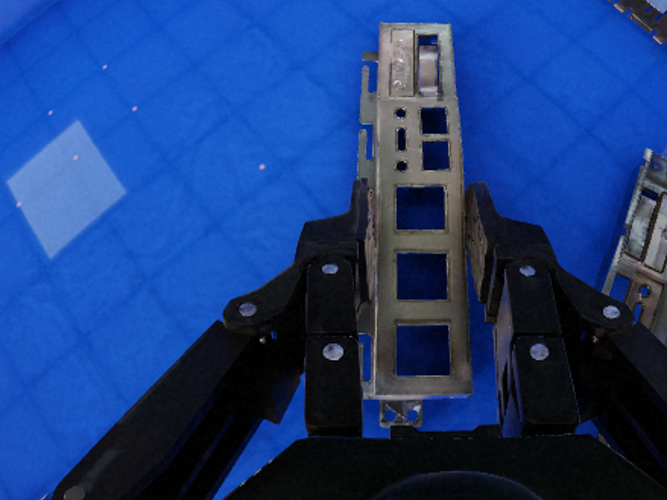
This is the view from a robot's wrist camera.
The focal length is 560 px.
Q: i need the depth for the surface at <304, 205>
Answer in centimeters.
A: 18.9 centimeters
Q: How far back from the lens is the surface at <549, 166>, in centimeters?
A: 18.6 centimeters
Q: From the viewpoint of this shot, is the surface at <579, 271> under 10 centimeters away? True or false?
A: false
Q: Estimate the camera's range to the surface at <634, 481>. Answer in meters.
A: 0.067 meters
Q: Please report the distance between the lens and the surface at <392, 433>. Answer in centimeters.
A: 8.4 centimeters
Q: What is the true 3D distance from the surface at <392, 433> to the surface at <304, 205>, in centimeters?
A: 11.5 centimeters
